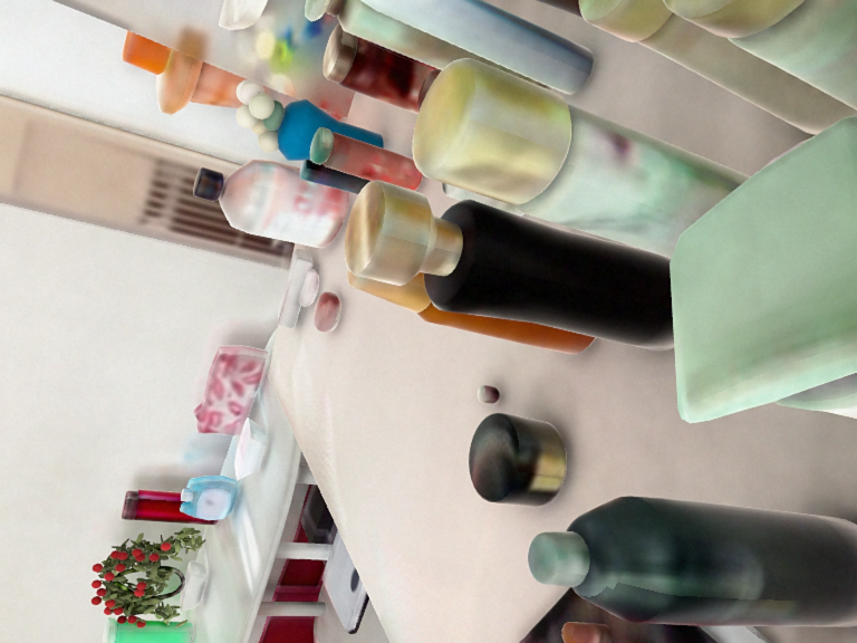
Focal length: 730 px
- Can I get the width of the black pot located at [508, 448] (cm)? Format: JSON
- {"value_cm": 6}
- Is the black bottle located at [565, 272] or the clear bottle located at [260, 188] the nearer one? Format: JSON
- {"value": "black bottle"}
- Work out how far the pale blue bottle located at [494, 29] is from the camera's viewpoint. (Unit: cm) Format: JSON
- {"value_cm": 42}
- Work out which of the dark green bottle located at [676, 579] and the black pot located at [508, 448] is closer to the camera. Format: JSON
- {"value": "dark green bottle"}
